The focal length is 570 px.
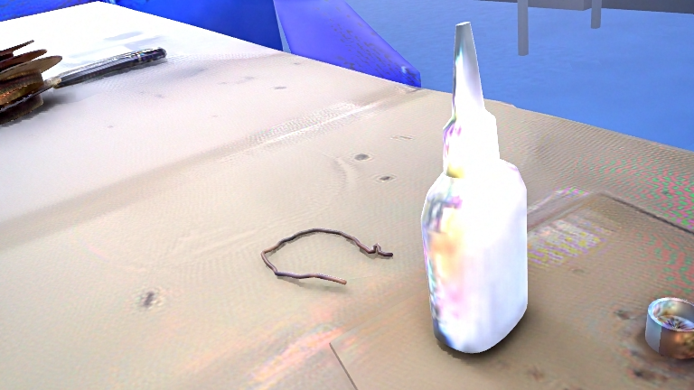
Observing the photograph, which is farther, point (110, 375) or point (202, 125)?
point (202, 125)

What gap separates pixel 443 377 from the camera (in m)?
0.193

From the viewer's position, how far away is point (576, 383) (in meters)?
0.182

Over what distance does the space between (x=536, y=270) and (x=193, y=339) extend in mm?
145

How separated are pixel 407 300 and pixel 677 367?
96 millimetres

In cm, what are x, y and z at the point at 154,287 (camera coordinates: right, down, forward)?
(-9.3, 4.5, 27.4)

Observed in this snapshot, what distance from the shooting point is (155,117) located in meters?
0.525

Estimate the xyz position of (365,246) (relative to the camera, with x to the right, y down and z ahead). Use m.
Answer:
(0.009, 0.025, 0.269)

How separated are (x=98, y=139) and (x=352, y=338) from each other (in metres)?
0.369

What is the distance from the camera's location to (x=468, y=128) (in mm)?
169

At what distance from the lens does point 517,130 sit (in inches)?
14.64

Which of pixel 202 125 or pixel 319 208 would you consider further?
pixel 202 125

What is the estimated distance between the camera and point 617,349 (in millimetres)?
192

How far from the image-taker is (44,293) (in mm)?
285

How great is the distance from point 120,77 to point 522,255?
25.06 inches

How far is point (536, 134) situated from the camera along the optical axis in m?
0.362

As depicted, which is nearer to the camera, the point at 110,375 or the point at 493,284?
the point at 493,284

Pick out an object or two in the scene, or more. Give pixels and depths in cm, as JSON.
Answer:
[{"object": "white glue bottle", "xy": [470, 190], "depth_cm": 17.3}, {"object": "thin bent strand", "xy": [267, 263], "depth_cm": 27.3}, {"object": "slim dark rod", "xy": [148, 57], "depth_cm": 73.0}]
